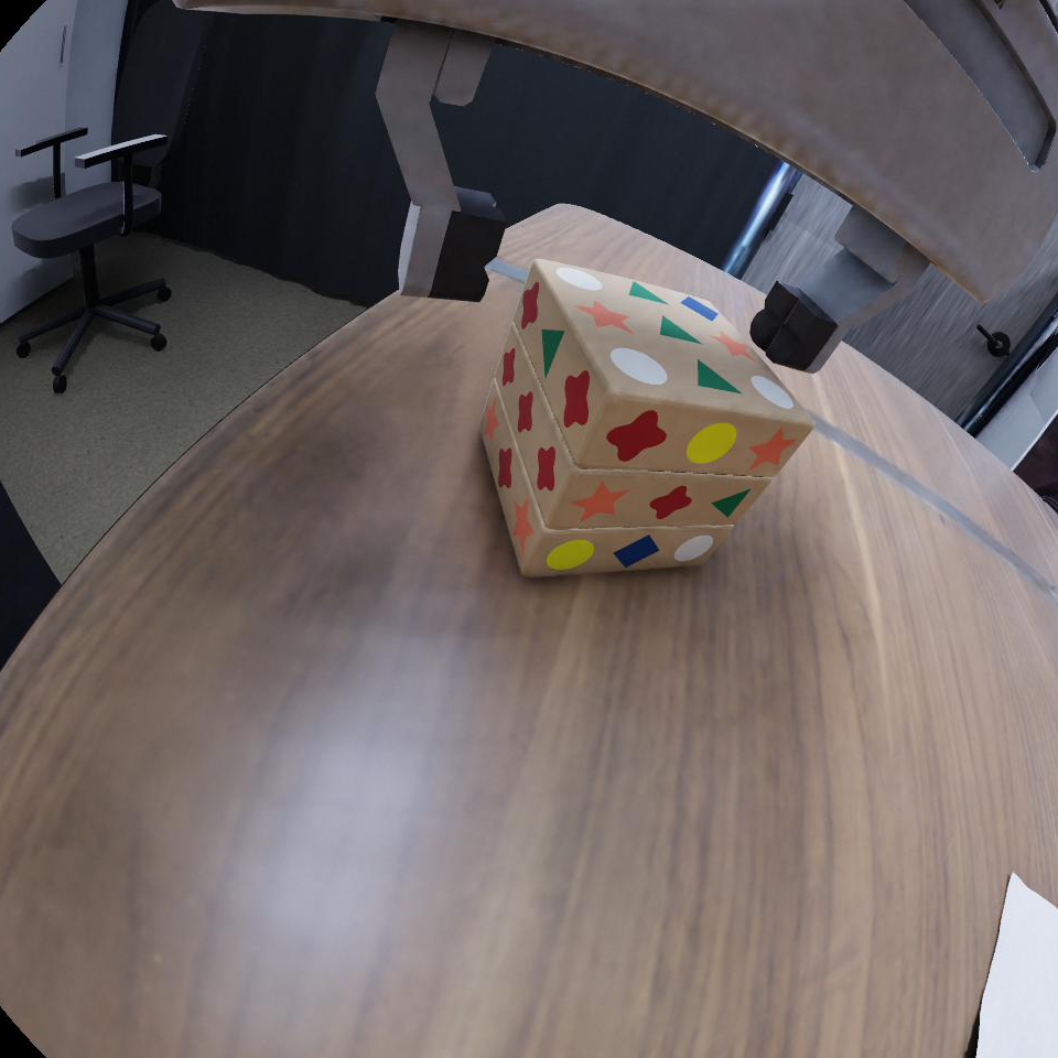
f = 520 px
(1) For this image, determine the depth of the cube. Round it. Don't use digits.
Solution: ten centimetres
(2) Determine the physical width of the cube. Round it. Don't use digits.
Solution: eight centimetres
